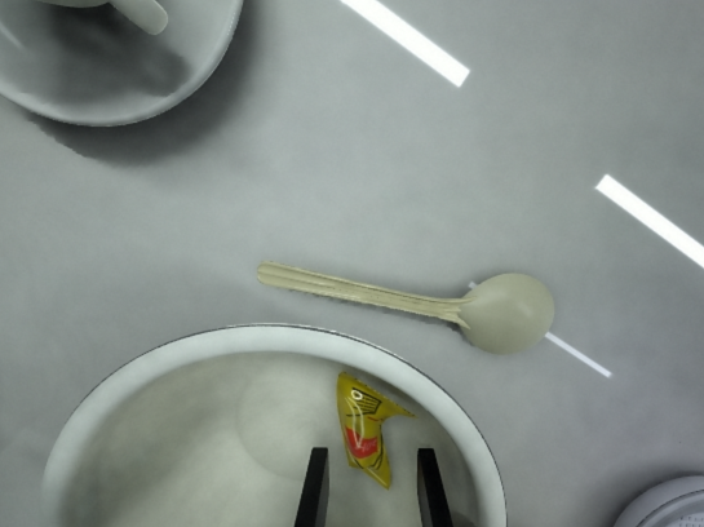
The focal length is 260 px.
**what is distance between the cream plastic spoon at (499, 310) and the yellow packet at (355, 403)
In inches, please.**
Approximately 3.1 inches

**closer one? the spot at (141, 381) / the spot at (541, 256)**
The spot at (141, 381)

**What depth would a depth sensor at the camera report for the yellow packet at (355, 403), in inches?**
Approximately 5.0 inches

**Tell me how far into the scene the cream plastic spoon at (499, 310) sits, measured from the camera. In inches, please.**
Approximately 4.7 inches

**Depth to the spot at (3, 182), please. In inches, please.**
Approximately 5.0 inches

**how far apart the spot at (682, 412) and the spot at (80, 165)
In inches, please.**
Approximately 12.9 inches

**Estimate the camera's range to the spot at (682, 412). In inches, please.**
Approximately 5.4 inches

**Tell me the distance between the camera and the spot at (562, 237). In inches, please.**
Approximately 4.7 inches

